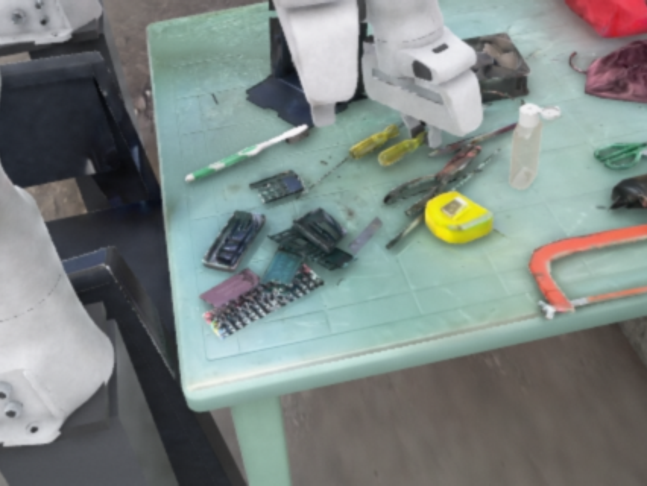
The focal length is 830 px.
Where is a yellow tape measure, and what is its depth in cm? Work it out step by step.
Pixel: (451, 208)
Opposite edges: (428, 203), (482, 235)
Size in the image = √((482 - 428)² + (235 - 203)²) = 63 px
True size ≈ 7.5 cm
Distance from the camera = focal length × true size / size in the image = 830 × 7.5 / 63 = 98.8 cm
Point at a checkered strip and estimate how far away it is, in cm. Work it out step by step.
Pixel: (231, 319)
Opposite edges: (211, 327), (315, 274)
Size in the image = √((315 - 211)² + (327 - 274)²) = 117 px
True size ≈ 13.8 cm
Distance from the camera = focal length × true size / size in the image = 830 × 13.8 / 117 = 97.9 cm
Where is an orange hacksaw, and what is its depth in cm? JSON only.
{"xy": [574, 243], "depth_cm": 95.4}
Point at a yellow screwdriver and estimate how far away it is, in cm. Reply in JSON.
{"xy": [385, 155], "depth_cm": 108.9}
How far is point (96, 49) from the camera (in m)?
1.51
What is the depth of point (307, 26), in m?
0.58
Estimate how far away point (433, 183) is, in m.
1.07
